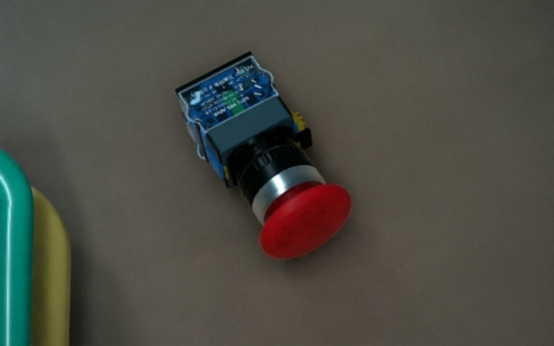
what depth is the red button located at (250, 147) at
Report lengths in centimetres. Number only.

47.2

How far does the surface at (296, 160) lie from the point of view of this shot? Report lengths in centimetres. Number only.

46.5

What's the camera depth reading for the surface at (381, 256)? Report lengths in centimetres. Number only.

47.8

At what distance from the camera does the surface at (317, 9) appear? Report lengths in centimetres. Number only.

53.5

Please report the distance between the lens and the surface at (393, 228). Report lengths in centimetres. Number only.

48.3

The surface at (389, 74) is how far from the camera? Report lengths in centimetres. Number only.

51.6

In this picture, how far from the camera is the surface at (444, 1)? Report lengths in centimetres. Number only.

53.2

